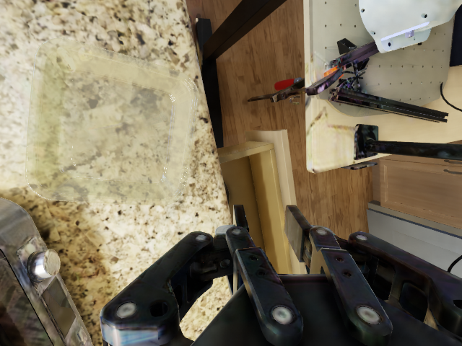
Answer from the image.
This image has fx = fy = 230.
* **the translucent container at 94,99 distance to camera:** 292mm
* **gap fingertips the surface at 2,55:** 329mm
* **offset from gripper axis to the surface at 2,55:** left by 269mm / up by 134mm
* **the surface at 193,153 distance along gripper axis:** 203mm
